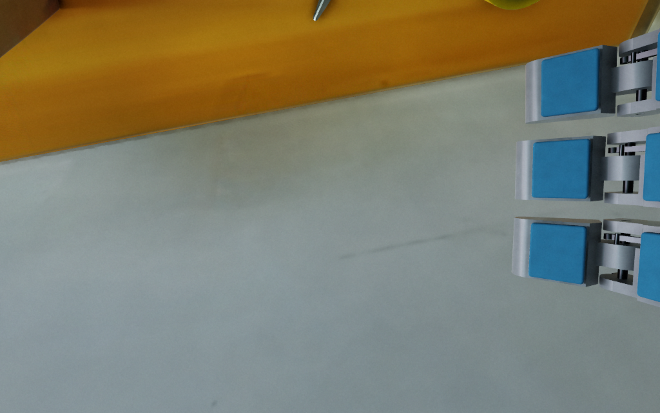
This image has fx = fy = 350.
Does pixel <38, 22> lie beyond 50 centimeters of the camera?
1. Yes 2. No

2

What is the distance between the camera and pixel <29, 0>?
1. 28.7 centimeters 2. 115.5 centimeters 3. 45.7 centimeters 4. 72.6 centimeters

1

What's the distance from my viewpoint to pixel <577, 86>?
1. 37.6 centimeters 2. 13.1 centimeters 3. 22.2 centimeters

2

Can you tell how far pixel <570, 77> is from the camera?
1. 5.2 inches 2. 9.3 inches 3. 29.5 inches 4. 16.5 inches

1

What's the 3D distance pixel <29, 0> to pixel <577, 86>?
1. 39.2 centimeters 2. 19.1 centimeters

1

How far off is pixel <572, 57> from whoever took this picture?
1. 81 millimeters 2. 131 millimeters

2

